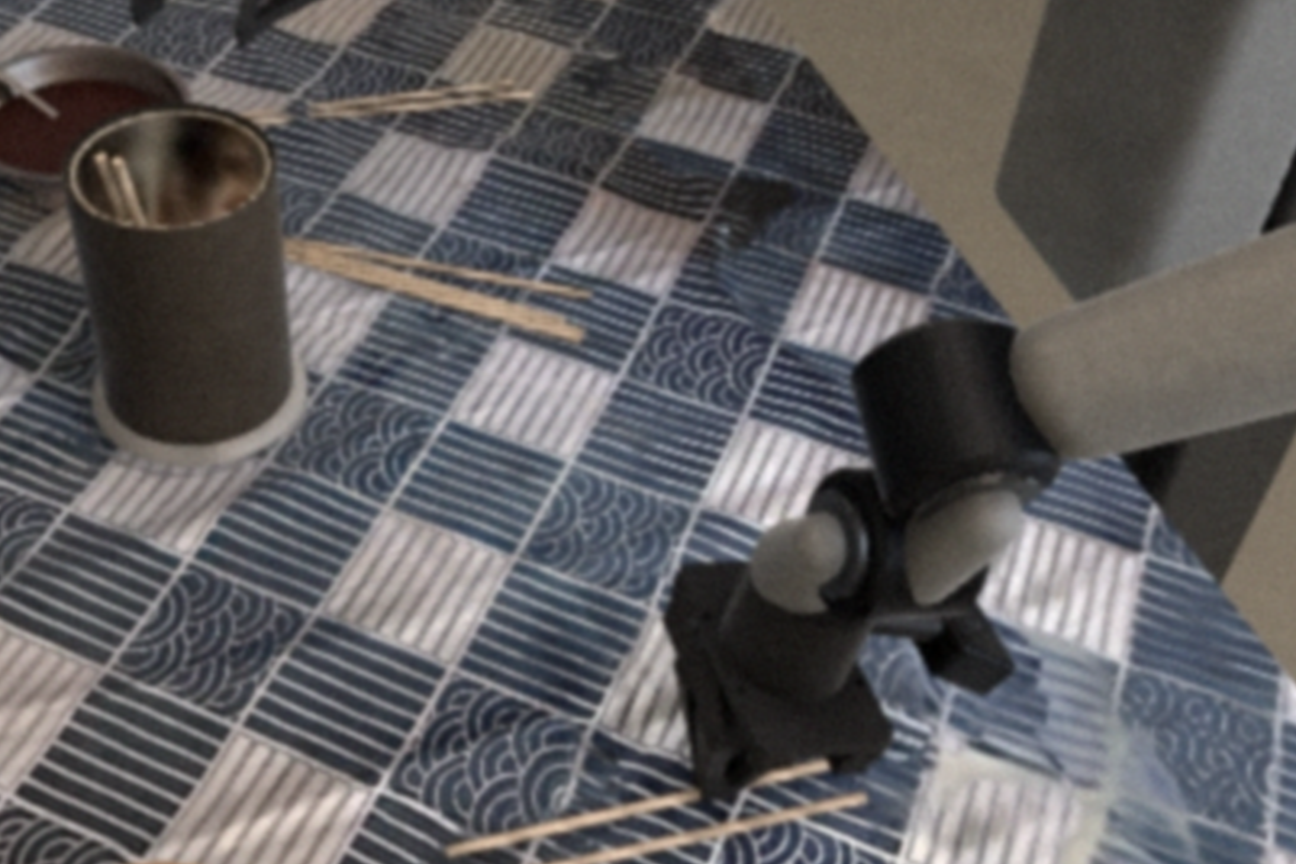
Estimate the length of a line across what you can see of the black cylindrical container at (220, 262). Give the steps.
Real span ≈ 19.9 cm
Opposite edges: (160, 103), (208, 467)
Span in pixels = √((208 − 160)² + (467 − 103)²) = 367 px
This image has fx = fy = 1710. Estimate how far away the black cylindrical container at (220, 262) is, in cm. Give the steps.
Distance = focal length × real span ÷ span in pixels = 1710 × 19.9 ÷ 367 = 92.7 cm
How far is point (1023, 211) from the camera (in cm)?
113.7
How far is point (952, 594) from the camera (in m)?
0.638
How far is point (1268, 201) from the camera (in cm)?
101.7
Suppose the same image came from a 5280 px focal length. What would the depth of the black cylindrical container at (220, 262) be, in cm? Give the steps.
Distance = focal length × real span ÷ span in pixels = 5280 × 19.9 ÷ 367 = 286.3 cm
